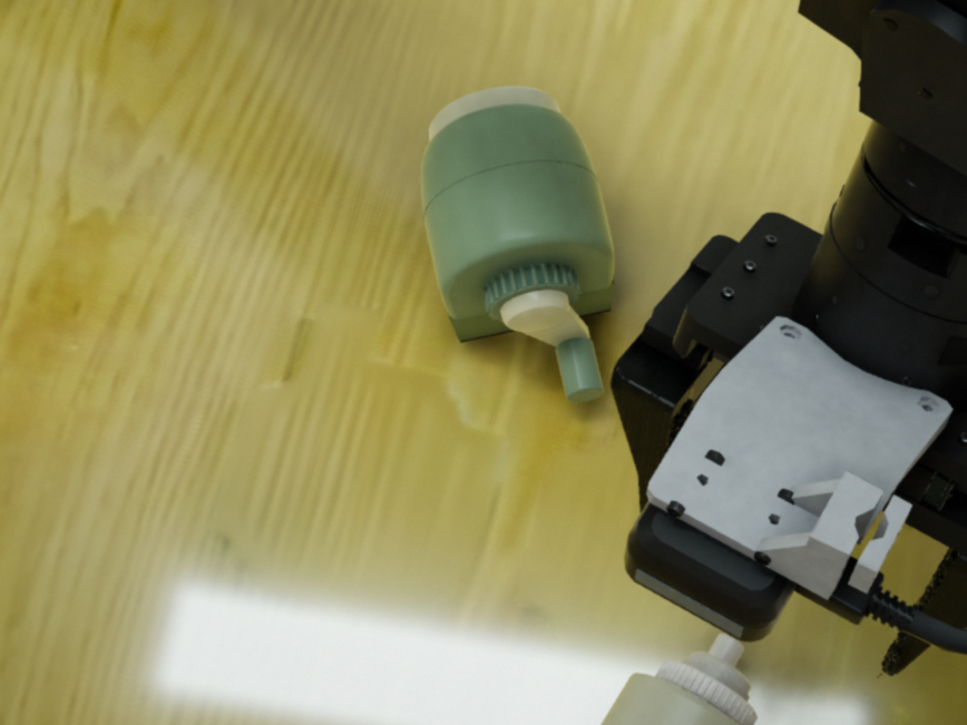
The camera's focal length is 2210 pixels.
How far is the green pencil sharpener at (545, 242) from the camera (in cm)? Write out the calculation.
Real size ≈ 6.2 cm
Opposite edges: (433, 266), (609, 229)
Apparent size = √((609 - 433)² + (266 - 229)²) = 180 px
Depth = focal length · real size / apparent size = 2210 · 6.2 / 180 = 76.1 cm
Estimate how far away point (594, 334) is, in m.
0.809
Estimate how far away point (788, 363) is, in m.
0.565
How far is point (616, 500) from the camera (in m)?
0.783
